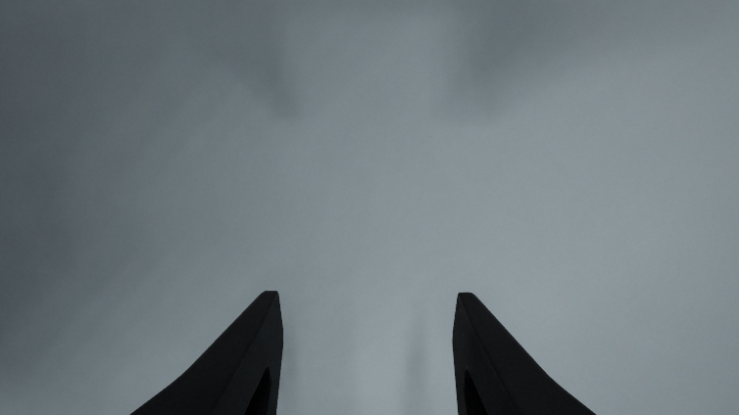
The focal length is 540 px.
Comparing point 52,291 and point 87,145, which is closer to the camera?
point 87,145

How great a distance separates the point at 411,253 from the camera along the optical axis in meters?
0.152

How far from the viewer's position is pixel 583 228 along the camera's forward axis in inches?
5.78

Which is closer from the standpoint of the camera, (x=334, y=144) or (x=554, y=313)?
(x=334, y=144)

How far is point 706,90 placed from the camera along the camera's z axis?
129mm

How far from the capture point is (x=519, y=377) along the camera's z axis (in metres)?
0.076

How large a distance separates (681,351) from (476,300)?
10.3 cm

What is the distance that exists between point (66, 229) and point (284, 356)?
0.074 metres

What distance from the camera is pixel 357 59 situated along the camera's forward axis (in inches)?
5.00

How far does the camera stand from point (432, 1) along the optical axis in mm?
121

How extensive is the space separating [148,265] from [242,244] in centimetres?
2.9

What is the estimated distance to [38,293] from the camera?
6.37 inches

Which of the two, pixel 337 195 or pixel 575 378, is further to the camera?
pixel 575 378

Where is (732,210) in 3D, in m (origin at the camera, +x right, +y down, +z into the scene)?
(0.096, 0.001, 0.143)

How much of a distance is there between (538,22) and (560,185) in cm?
4.3

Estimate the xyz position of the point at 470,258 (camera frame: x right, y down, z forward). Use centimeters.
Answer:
(2.9, 1.5, 15.2)

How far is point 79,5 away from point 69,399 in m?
0.132

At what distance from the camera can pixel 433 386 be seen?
0.176m

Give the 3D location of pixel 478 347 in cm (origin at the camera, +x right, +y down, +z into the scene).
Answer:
(1.8, 2.3, 8.7)

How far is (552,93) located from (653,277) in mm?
65

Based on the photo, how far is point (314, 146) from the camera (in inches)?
5.42
